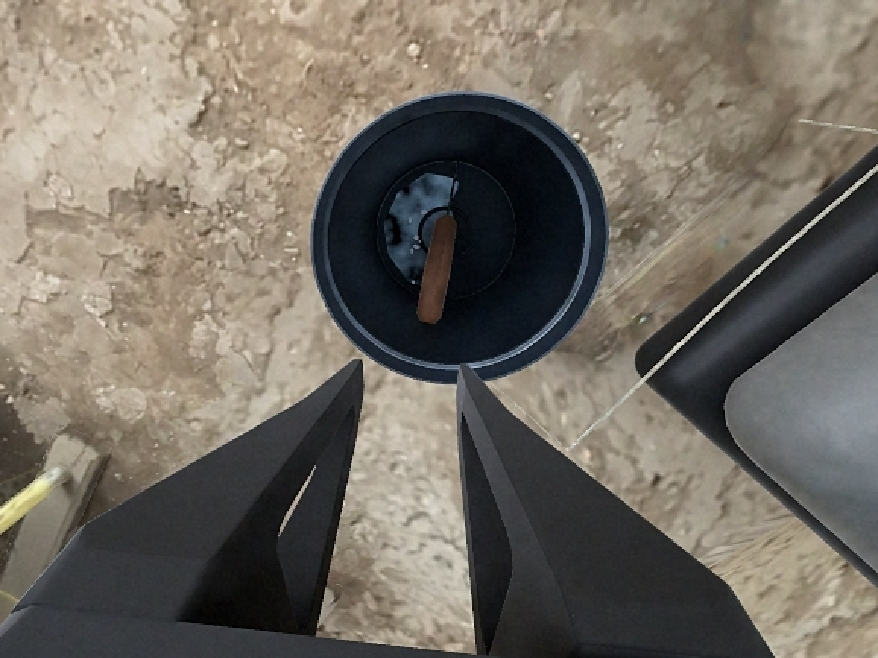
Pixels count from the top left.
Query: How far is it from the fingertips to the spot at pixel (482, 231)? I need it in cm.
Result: approximately 16.6 centimeters
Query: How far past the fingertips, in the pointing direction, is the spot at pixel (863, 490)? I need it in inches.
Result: approximately 1.4 inches
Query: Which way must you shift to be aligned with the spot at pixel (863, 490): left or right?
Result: right
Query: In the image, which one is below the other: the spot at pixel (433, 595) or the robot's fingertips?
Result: the spot at pixel (433, 595)
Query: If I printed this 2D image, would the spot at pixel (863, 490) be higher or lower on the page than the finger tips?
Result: lower
